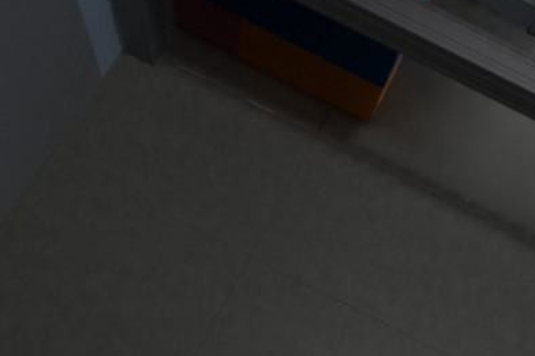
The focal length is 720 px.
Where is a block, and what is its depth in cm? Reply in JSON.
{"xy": [224, 23], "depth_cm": 140.6}
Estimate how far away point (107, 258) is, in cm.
132.2
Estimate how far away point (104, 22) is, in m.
1.327
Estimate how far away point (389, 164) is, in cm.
147.5
